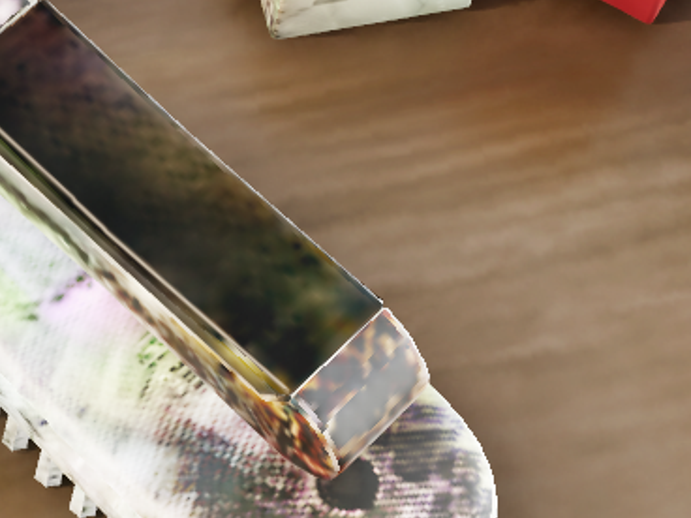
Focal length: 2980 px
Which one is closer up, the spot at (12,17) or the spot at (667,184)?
The spot at (12,17)
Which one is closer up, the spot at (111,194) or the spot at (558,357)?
The spot at (111,194)
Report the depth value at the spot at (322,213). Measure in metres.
Approximately 0.412 m
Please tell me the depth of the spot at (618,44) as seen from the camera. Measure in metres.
Approximately 0.429 m
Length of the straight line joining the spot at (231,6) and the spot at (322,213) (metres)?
Approximately 0.035 m
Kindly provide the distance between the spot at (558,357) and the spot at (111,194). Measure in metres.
Approximately 0.090 m
